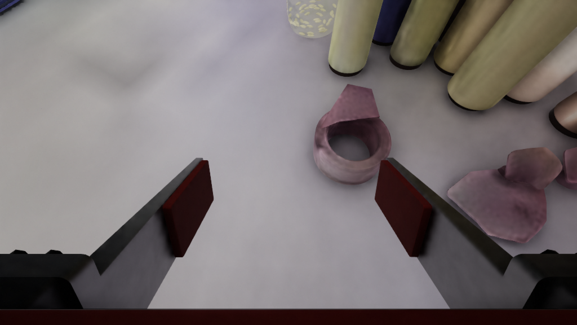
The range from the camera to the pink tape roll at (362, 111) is 20.1 centimeters.
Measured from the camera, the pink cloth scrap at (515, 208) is 17.9 centimeters away.
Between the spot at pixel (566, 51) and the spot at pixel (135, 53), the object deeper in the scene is the spot at pixel (135, 53).
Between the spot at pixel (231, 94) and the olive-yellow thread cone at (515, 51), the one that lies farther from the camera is the spot at pixel (231, 94).
